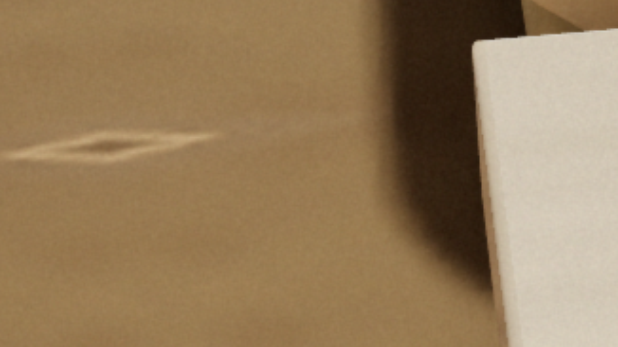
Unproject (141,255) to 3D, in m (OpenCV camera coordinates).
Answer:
(-0.018, 0.009, 0.288)

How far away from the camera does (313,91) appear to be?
0.312 meters

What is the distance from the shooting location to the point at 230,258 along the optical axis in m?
0.286

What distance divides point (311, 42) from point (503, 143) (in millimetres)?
94

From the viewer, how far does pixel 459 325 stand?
272 millimetres

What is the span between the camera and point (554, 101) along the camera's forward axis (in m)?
0.234

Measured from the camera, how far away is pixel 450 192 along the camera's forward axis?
29.2cm

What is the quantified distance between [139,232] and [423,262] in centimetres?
3.2

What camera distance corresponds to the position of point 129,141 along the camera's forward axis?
307mm

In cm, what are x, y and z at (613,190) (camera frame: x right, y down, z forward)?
(2.5, 0.1, 22.2)

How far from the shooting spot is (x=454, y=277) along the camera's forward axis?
0.915 feet

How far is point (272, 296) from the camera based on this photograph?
10.99 inches

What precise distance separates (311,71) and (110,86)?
0.079ft

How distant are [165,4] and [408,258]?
0.064 m

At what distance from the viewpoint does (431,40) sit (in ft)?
1.046

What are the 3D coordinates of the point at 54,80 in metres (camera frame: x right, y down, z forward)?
(-0.031, -0.011, 0.319)
